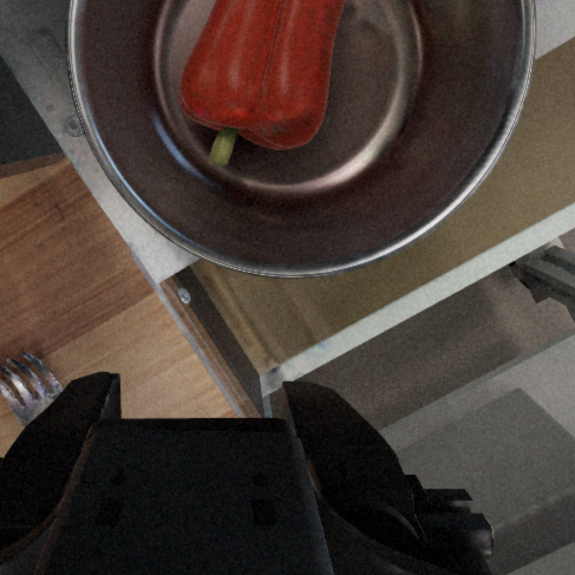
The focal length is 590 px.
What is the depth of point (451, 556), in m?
0.099
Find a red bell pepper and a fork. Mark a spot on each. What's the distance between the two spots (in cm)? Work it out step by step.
Red bell pepper: pixel (267, 79), depth ≈ 15.6 cm
Fork: pixel (34, 403), depth ≈ 24.3 cm
Difference across the image ≈ 14.1 cm
Depth difference = 24.3 - 15.6 = 8.7 cm
Distance = sqrt(difference across the image^2 + depth difference^2) = sqrt(14.1^2 + 8.7^2) = 16.6 cm
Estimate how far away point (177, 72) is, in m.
0.194
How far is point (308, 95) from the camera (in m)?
0.156
